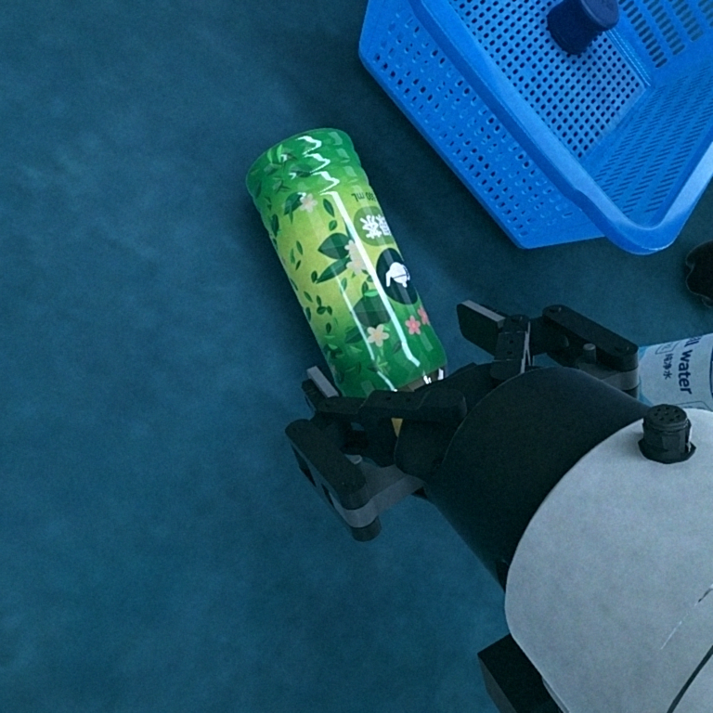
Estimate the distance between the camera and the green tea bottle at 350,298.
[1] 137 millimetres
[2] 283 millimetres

[2] 283 millimetres

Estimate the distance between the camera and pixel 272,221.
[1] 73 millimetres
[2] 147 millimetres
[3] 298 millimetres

[3] 298 millimetres

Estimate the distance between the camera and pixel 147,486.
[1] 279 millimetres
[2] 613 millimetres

[1] 279 millimetres

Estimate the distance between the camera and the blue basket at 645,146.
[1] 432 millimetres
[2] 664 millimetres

[1] 432 millimetres

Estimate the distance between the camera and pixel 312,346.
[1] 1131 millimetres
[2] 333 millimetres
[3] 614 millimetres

[2] 333 millimetres

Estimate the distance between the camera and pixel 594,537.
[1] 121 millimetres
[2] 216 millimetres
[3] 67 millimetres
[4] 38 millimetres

[1] 121 millimetres

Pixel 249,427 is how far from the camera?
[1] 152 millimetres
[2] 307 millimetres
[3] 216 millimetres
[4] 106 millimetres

[2] 307 millimetres

